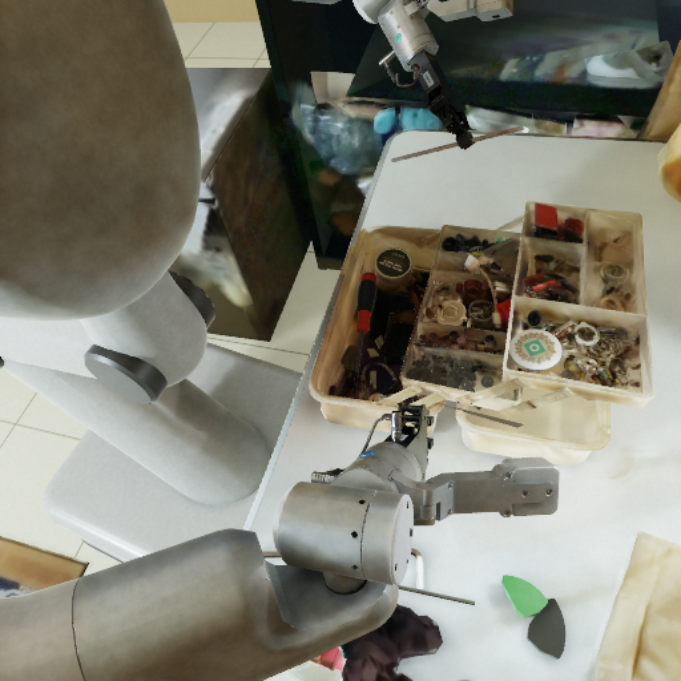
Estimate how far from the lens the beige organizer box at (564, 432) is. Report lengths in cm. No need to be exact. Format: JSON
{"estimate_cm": 78}

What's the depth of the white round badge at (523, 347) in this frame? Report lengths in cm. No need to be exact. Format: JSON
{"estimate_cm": 66}

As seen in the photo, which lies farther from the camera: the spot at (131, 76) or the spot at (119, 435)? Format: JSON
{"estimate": "spot at (119, 435)"}

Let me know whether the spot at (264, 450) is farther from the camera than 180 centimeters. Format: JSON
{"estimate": false}

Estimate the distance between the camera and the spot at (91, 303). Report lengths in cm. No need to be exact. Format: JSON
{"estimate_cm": 49}

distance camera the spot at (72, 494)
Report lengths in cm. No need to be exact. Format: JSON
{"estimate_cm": 109}

